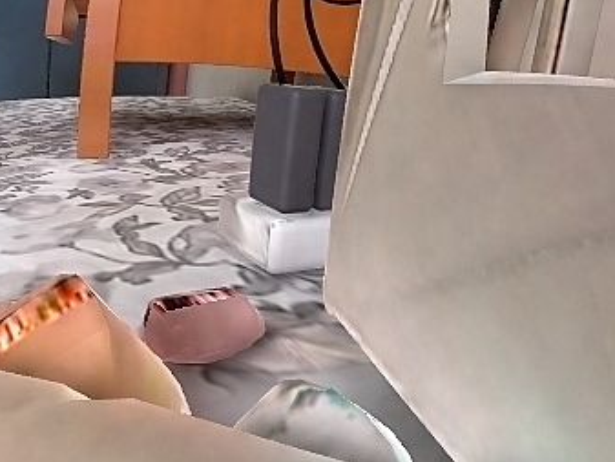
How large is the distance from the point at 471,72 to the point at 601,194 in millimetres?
56

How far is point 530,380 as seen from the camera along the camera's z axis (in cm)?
10.5

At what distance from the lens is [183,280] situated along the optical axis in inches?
10.78

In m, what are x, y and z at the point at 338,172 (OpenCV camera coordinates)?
(0.010, -0.020, 0.203)

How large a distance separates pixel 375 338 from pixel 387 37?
90 millimetres

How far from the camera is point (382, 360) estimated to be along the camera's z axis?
0.535ft

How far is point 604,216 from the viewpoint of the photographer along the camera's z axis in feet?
0.293

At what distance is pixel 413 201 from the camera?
0.478 feet

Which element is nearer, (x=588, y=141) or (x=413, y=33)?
(x=588, y=141)

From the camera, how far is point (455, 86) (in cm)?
12.8

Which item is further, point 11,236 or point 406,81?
point 11,236

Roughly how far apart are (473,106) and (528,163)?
0.023 m

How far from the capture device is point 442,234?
133 millimetres

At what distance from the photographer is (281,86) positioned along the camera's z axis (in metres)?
0.282

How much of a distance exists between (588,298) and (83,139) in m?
0.545

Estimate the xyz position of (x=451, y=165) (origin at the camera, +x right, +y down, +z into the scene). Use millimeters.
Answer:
(32, -15, 129)
